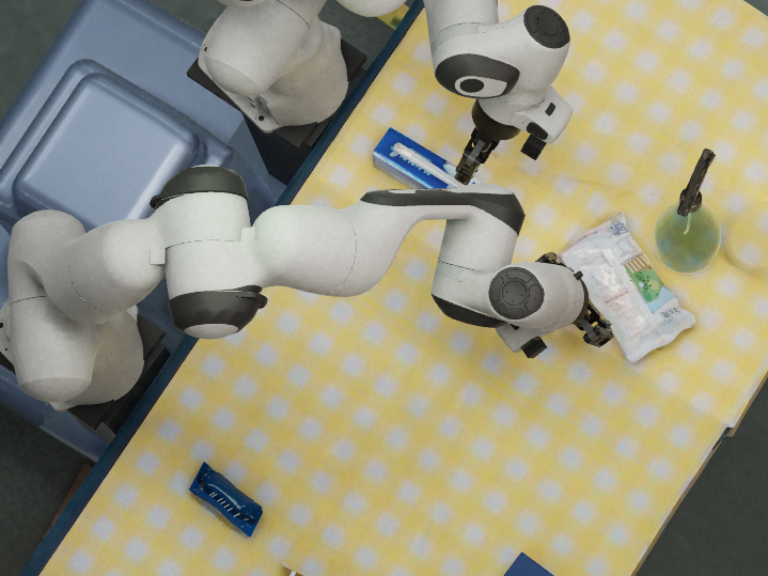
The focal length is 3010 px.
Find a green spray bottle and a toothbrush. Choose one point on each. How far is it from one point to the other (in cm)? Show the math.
Green spray bottle: at (687, 246), depth ≈ 420.8 cm
Toothbrush: at (417, 157), depth ≈ 433.0 cm
Offset in the image plane ≈ 40.4 cm
Depth offset = 433.0 - 420.8 = 12.2 cm
Total distance = √(offset in the image plane² + depth offset²) = √(40.4² + 12.2²) = 42.2 cm
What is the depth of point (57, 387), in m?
3.931
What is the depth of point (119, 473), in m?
4.287
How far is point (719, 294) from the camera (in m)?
4.323
